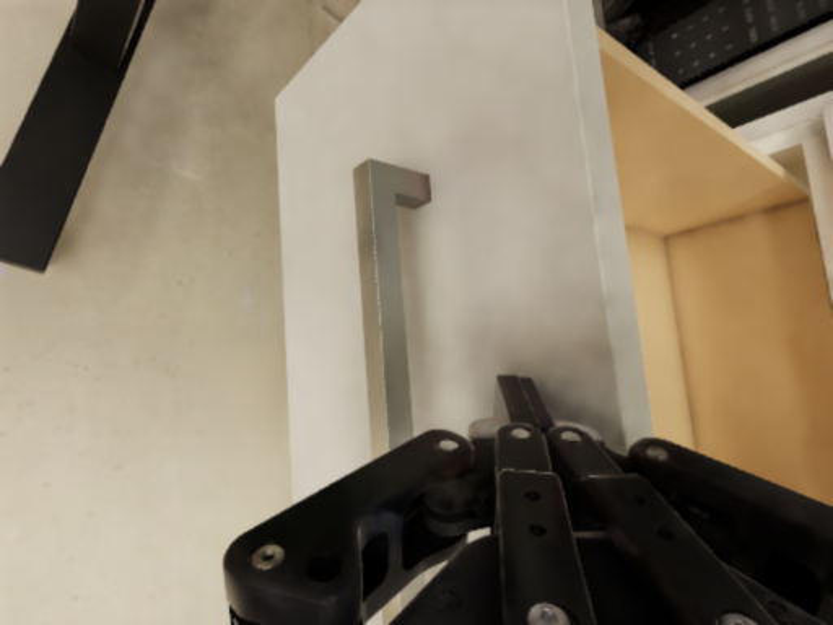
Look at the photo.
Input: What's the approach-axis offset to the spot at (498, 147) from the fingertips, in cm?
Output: 4.0 centimeters.
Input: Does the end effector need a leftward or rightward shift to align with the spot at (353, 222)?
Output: Left.
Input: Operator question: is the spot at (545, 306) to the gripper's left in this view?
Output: No.
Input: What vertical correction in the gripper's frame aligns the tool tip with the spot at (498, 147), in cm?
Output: 8.4 centimeters up.
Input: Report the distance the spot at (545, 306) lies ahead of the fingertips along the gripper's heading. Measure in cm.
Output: 0.7 centimeters.
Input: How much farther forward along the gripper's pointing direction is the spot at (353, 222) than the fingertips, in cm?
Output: 10.5 centimeters.
